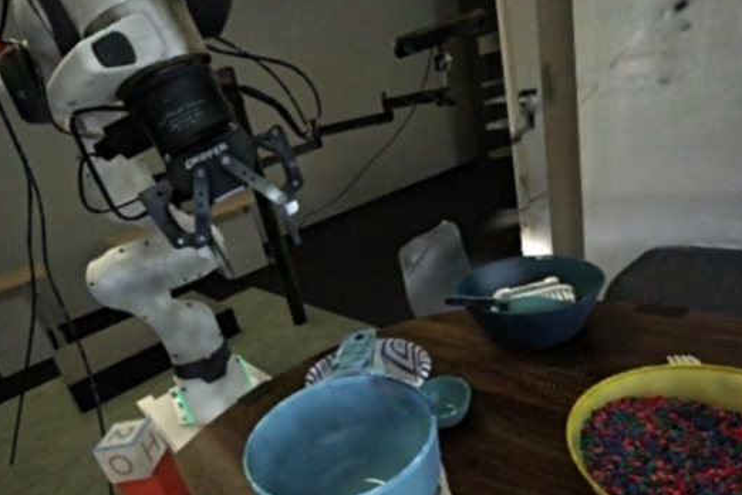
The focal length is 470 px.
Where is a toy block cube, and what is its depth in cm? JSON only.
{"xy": [135, 458], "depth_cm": 31.9}
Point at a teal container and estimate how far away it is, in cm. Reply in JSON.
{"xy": [347, 434], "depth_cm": 26.6}
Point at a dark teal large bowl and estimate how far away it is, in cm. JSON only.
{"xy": [565, 326], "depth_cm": 53.5}
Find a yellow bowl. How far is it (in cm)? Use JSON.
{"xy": [728, 390], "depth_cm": 36.5}
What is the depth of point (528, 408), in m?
0.477
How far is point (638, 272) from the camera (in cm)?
137.9
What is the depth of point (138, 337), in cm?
138.8
